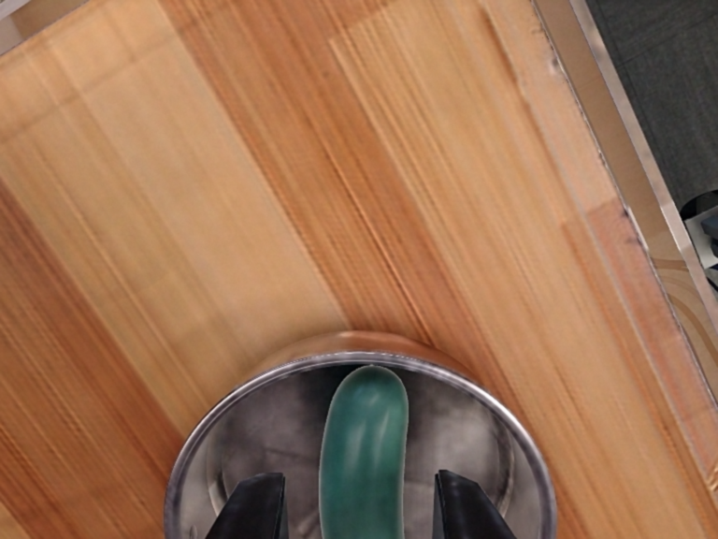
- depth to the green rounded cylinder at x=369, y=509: 168 millimetres
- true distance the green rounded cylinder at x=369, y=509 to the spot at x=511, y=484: 48 millimetres
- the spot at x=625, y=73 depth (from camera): 661 millimetres
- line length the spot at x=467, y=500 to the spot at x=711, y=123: 652 millimetres
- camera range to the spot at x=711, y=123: 674 millimetres
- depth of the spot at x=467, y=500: 154 millimetres
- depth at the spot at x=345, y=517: 170 millimetres
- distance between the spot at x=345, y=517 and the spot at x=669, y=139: 636 millimetres
